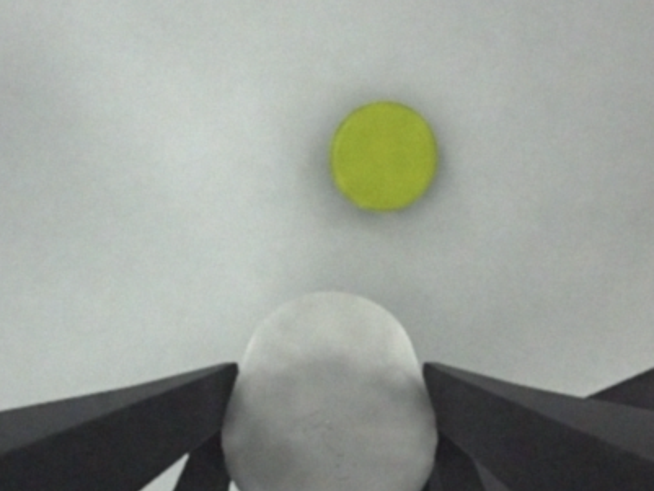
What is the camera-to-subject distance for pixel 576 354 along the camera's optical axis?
0.154 m

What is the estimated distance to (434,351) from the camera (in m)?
0.155

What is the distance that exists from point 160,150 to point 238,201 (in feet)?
0.088

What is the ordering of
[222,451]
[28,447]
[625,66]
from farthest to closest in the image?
[625,66]
[222,451]
[28,447]

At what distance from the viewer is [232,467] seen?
8.3 cm

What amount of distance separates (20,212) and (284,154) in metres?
0.083

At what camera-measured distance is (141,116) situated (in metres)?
0.142

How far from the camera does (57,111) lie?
0.142m

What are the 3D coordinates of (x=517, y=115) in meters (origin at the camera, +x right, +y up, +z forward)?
(0.055, 0.038, 0.138)

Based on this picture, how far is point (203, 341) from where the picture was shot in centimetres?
15.6

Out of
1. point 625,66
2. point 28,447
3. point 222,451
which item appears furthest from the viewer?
point 625,66

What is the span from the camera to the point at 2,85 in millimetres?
141

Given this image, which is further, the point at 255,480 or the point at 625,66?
the point at 625,66

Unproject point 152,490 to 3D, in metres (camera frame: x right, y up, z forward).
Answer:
(-0.061, -0.086, 0.169)

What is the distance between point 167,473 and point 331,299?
112 mm

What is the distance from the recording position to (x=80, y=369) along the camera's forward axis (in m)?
0.160

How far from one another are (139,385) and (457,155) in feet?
0.361

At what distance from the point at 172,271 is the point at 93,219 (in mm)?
28

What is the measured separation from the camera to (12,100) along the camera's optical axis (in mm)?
142

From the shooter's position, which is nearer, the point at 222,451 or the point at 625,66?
the point at 222,451

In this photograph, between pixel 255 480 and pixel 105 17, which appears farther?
pixel 105 17

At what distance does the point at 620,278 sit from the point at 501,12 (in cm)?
8.7

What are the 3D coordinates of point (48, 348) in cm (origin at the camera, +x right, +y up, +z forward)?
(-9.1, -3.3, 15.8)
